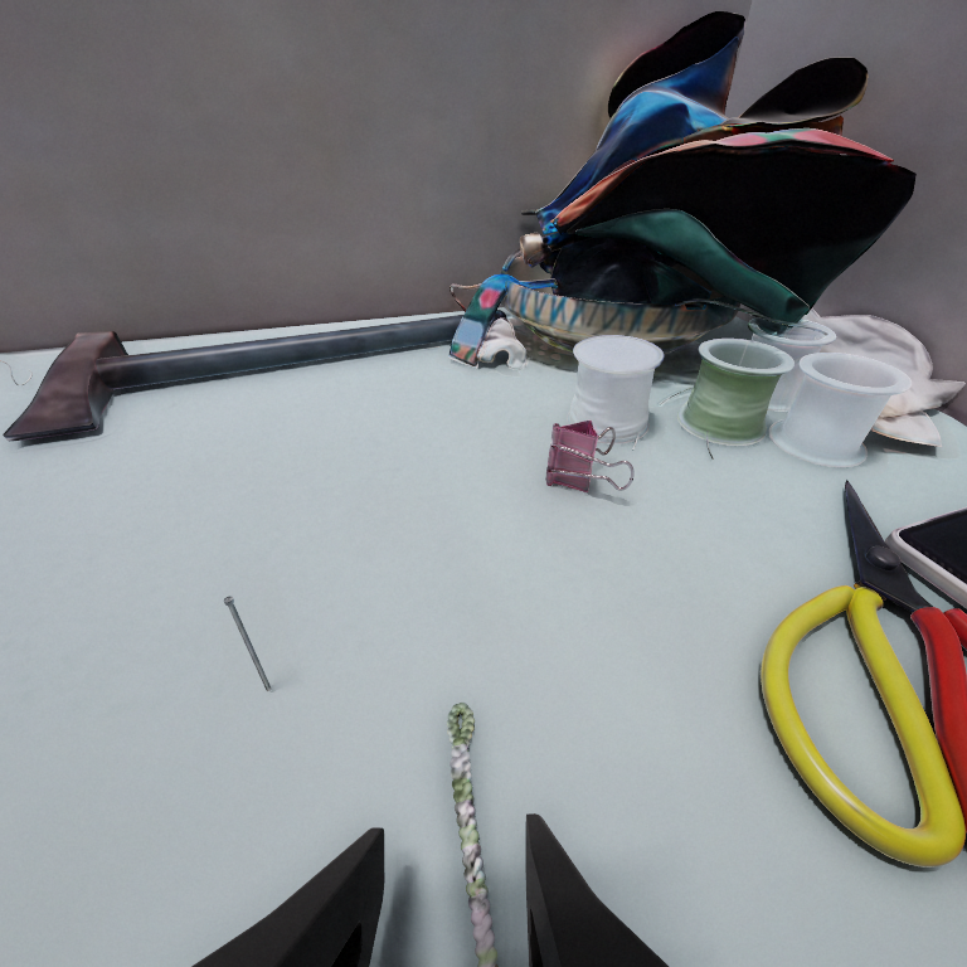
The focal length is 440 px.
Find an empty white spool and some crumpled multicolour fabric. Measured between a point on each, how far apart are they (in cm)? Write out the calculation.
Empty white spool: pixel (841, 392), depth: about 21.6 cm
Crumpled multicolour fabric: pixel (681, 193), depth: about 25.3 cm
Offset in the image plane: about 13.9 cm
Depth offset = 25.3 - 21.6 = 3.7 cm
Total distance = sqrt(offset in the image plane^2 + depth offset^2) = sqrt(13.9^2 + 3.7^2) = 14.4 cm
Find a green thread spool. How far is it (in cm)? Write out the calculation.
Location: (735, 416)
Edge pixels: (695, 382), (766, 412)
Apparent size = sqrt((766 - 695)^2 + (412 - 382)^2) = 77 px
True size: about 4.2 cm
Distance = focal length * true size / apparent size = 440 * 4.2 / 77 = 24.0 cm
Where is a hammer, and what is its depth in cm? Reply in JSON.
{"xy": [63, 402], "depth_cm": 25.6}
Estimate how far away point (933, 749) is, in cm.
11.9
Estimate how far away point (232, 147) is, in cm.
31.8
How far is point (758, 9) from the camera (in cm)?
35.0
